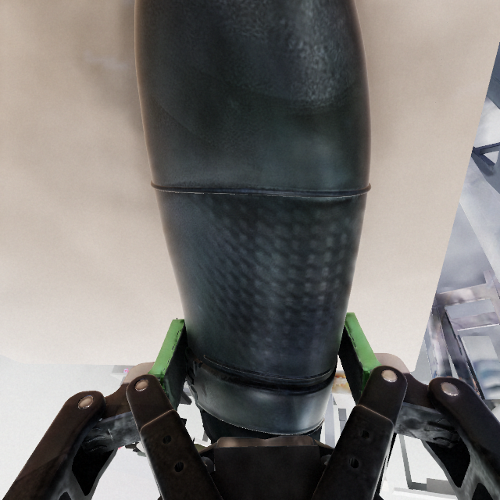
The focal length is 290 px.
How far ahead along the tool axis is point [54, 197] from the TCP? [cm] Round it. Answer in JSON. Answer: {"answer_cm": 3}
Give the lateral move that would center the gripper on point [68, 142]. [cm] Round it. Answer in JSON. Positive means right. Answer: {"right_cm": -9}
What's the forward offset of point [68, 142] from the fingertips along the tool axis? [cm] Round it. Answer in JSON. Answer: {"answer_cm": 1}
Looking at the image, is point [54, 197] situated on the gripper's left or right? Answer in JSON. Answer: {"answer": "left"}
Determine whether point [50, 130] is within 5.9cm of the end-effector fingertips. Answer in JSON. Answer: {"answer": false}
